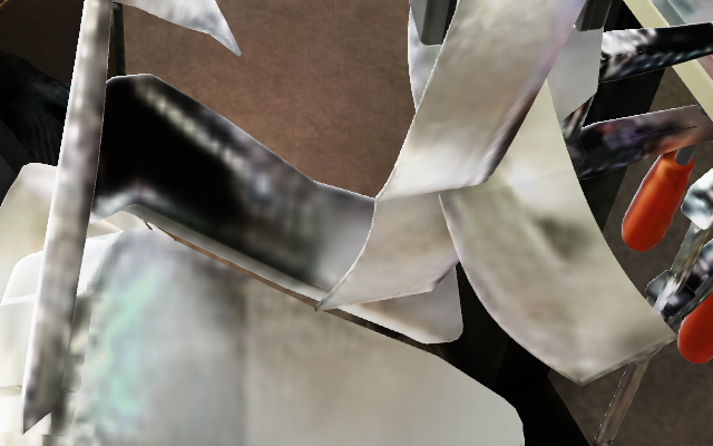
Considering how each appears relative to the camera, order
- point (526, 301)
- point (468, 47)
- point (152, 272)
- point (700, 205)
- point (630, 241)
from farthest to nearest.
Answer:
point (630, 241) > point (700, 205) > point (152, 272) > point (526, 301) > point (468, 47)

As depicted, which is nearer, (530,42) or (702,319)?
(530,42)

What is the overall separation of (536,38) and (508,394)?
1171mm

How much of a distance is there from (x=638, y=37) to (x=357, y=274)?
51.3 centimetres

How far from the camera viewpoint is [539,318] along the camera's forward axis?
416mm

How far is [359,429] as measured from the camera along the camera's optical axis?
470 millimetres

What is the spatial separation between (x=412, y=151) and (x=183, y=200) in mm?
79

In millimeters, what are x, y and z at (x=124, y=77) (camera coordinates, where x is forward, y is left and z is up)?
(465, 61, 38)

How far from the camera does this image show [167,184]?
18.32 inches

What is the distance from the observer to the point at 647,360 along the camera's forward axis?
0.998m

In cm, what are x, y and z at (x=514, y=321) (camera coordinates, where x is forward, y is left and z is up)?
(41.5, -3.7, -2.3)

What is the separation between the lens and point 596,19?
0.410 metres

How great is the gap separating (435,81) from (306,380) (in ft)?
0.346

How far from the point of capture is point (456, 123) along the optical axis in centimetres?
41.2

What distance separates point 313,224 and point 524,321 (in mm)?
86

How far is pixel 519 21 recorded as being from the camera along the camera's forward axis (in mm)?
392

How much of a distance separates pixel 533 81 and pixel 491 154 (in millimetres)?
27

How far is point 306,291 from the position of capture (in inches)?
19.33

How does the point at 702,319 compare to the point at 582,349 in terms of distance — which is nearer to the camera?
the point at 582,349

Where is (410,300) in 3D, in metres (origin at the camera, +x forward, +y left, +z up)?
(0.489, -0.015, -0.021)

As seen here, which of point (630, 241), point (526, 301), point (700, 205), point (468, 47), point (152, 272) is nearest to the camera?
point (468, 47)

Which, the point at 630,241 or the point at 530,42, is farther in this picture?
the point at 630,241

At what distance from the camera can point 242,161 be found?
0.474 m
